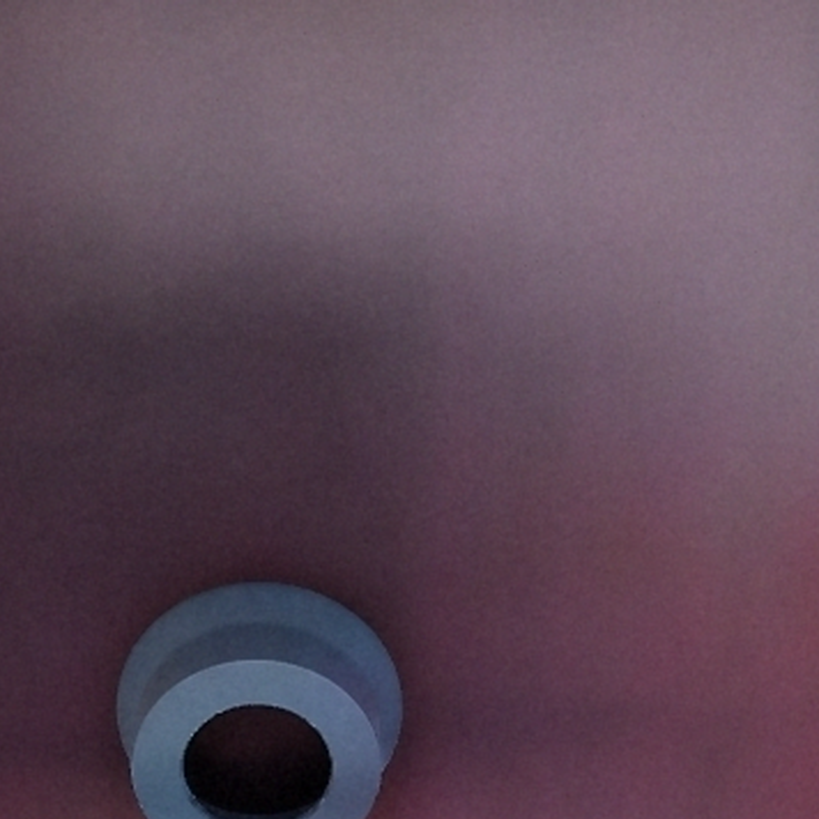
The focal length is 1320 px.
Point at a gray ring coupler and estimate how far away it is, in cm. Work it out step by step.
Pixel: (164, 682)
Edge pixels: (120, 726), (400, 726)
Size in the image = 400 - 120 = 280 px
True size ≈ 3.7 cm
Distance from the camera = focal length × true size / size in the image = 1320 × 3.7 / 280 = 17.4 cm
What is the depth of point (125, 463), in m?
0.163
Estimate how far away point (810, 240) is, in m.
0.157
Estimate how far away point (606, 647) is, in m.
0.177
